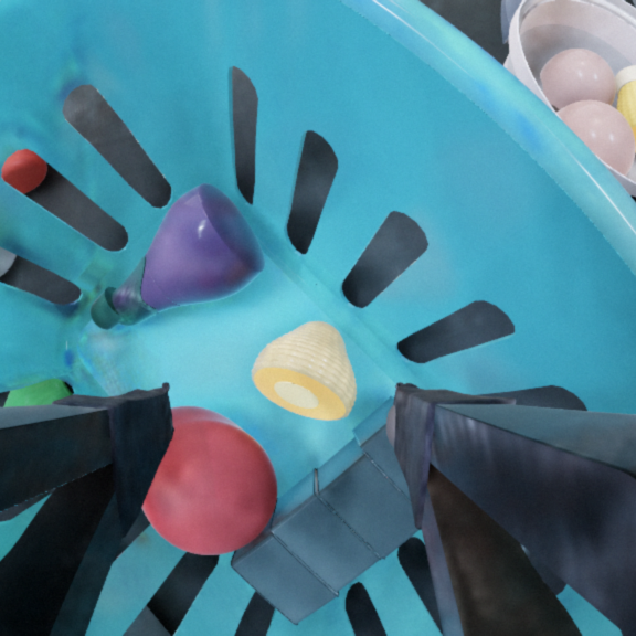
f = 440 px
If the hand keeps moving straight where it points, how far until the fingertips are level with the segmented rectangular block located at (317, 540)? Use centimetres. It's 2.9 centimetres.
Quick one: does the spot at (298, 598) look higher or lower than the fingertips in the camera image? In the camera image, the spot at (298, 598) appears lower than the fingertips.
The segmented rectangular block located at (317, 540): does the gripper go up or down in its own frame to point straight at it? Move down.
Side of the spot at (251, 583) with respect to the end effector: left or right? Pretty sure it's left.
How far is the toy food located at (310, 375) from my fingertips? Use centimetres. approx 5.2 centimetres
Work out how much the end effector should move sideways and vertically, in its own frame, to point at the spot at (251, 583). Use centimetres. To line the gripper up with the spot at (251, 583) in its own frame, it should move 1.8 centimetres left and 9.0 centimetres down.
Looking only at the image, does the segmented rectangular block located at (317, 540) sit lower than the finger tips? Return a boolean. True.
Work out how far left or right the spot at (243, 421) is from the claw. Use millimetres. Around 26 millimetres left.
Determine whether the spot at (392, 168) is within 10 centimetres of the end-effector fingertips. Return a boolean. True
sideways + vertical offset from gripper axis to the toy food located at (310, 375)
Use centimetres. The gripper should go 0.5 centimetres right and 1.6 centimetres down.
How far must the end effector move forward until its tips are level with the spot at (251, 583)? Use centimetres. Roughly 2.1 centimetres ahead of the tips.
